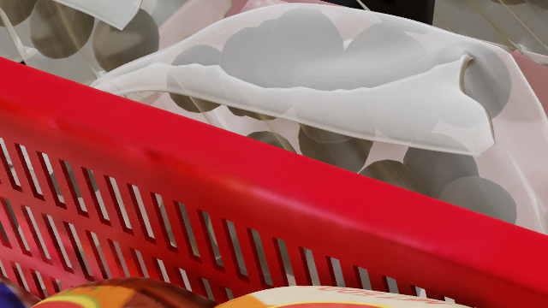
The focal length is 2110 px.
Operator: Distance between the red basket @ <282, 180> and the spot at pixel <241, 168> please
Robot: Roughly 0.012 m
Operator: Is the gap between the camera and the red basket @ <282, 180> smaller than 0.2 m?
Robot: Nope
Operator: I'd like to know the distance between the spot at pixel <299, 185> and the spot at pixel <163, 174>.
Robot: Roughly 0.043 m
